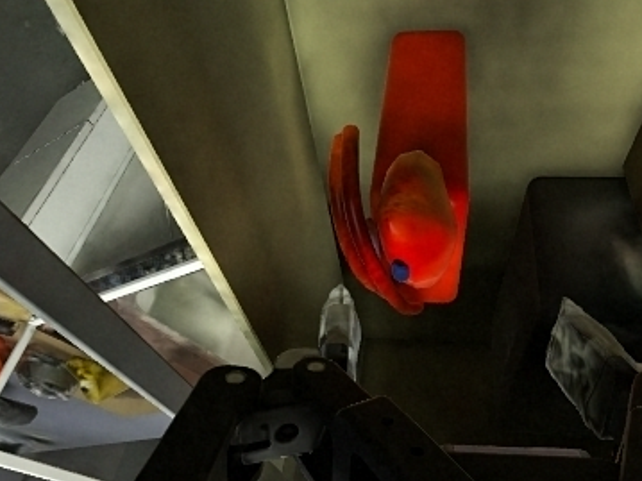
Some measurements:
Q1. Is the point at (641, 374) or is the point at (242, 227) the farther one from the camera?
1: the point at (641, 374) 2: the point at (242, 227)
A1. 2

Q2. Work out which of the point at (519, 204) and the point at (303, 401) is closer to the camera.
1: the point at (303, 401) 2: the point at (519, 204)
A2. 1

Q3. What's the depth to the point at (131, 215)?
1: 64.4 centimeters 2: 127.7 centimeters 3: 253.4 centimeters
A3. 2

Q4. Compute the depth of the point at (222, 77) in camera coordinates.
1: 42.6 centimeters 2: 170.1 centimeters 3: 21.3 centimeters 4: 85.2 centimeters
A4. 3

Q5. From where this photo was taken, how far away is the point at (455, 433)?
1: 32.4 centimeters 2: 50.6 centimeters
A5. 2

